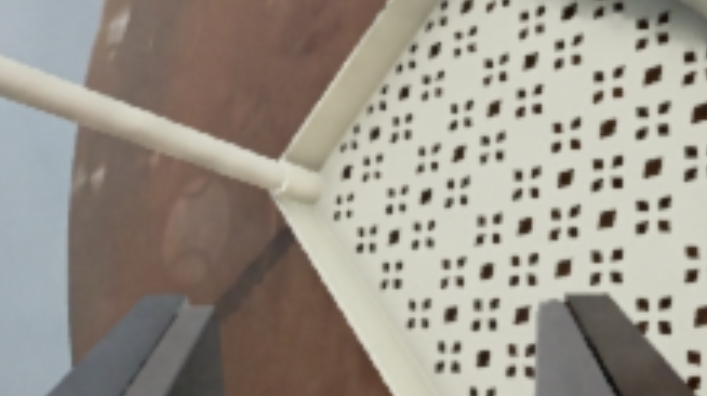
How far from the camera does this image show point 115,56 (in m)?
0.698

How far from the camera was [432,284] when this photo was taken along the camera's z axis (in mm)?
364

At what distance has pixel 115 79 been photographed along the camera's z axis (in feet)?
2.252

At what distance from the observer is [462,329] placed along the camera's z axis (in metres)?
0.345

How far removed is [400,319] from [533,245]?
0.078 metres

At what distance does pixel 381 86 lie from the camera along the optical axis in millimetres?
428

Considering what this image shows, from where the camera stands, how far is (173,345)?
6.6 cm

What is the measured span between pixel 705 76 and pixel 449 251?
0.431 ft

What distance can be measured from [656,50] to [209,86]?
0.341m

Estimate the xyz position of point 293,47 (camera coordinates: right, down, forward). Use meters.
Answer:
(-0.036, -0.093, 0.510)

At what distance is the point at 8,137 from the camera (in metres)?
1.542

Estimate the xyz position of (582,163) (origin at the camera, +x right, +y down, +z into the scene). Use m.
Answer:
(0.095, -0.014, 0.324)

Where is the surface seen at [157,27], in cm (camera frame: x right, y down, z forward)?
(-15.4, -13.3, 65.4)

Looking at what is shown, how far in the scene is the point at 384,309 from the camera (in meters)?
0.382

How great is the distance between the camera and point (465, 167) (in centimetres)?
36.9
